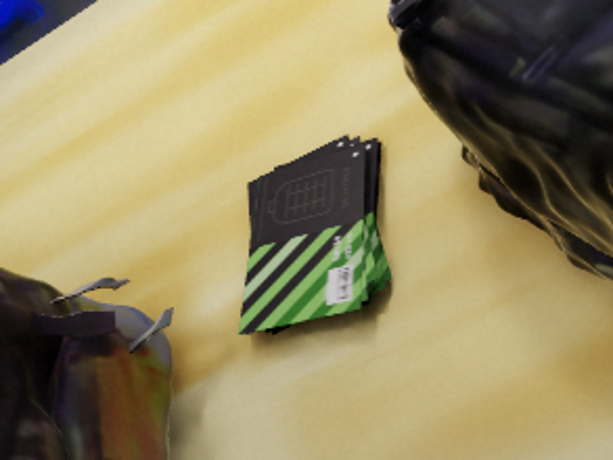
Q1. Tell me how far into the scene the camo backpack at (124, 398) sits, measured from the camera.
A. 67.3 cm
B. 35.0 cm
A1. A

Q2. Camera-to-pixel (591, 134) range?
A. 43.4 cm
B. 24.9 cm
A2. A

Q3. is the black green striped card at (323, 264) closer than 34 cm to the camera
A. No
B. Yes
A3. A

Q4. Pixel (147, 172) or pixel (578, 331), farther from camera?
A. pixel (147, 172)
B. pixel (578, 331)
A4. A

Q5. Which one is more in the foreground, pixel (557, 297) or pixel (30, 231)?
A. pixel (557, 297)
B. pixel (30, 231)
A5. A

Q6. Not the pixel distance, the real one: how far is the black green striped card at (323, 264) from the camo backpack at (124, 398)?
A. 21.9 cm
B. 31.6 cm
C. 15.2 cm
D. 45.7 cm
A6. A

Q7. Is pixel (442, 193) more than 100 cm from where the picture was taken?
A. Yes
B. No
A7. B

